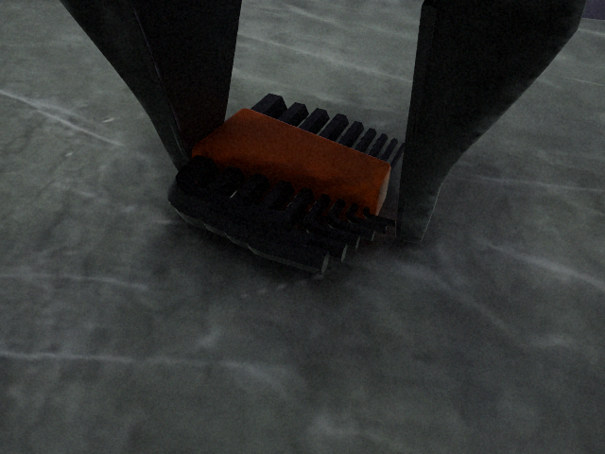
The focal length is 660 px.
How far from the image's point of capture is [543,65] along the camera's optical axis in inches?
4.13

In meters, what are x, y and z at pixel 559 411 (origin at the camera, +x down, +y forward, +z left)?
(0.034, 0.121, -0.047)

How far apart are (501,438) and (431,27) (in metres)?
0.07

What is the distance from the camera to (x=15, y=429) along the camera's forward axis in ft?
0.36

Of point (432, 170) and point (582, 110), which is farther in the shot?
point (582, 110)

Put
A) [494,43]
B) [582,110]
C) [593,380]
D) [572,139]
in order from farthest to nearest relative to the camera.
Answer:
[582,110], [572,139], [593,380], [494,43]

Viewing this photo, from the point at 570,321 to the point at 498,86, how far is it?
0.193ft

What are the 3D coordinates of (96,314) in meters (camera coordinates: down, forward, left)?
(0.018, 0.133, 0.041)

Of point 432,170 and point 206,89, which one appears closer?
point 432,170

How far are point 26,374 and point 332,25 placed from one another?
0.753 feet

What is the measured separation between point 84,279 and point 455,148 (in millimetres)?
81

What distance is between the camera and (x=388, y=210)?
0.17 metres

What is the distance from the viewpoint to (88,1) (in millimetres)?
134

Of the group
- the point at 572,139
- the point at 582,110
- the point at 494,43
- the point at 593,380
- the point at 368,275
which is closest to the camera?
the point at 494,43

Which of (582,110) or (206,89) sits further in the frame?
(582,110)

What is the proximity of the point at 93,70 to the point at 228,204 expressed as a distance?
0.384 ft

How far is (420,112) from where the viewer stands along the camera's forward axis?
0.406 ft

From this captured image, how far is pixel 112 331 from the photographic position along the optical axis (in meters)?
0.13

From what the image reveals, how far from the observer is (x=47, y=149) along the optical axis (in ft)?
0.61

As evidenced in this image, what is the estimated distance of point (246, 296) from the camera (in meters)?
0.14

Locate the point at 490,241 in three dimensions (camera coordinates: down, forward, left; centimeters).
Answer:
(0.4, 16.5, -4.7)

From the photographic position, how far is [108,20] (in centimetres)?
13.7

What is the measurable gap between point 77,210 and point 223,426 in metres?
0.08
